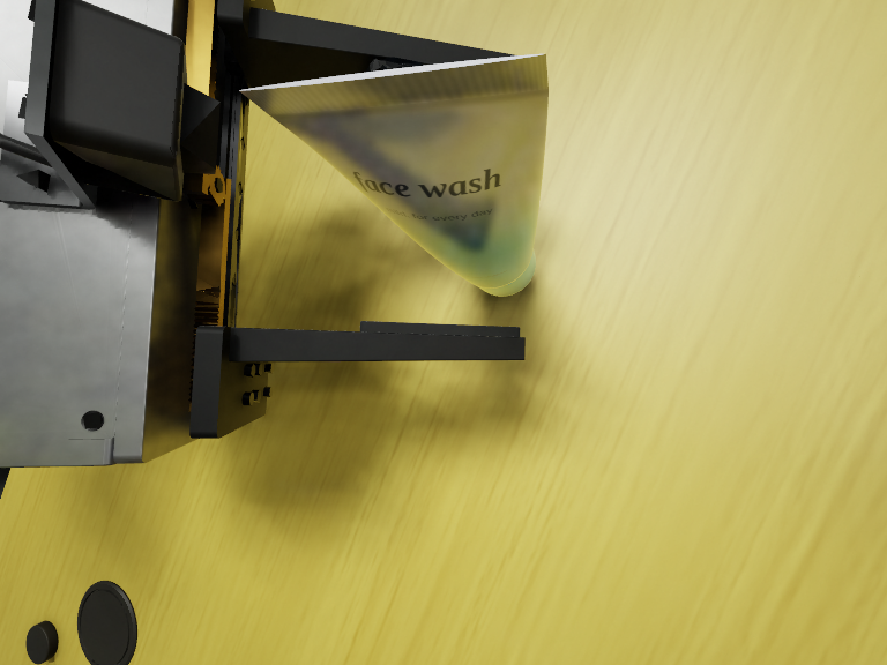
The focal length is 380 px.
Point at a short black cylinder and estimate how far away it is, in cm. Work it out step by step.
Position in the image: (38, 652)
Edge pixels: (33, 625), (50, 659)
Apparent size = √((50 - 33)² + (659 - 625)²) = 38 px
Real size ≈ 2.5 cm
Depth = focal length · real size / apparent size = 380 · 2.5 / 38 = 25.0 cm
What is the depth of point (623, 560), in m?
0.154
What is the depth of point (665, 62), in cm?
16.1
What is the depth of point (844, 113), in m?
0.141
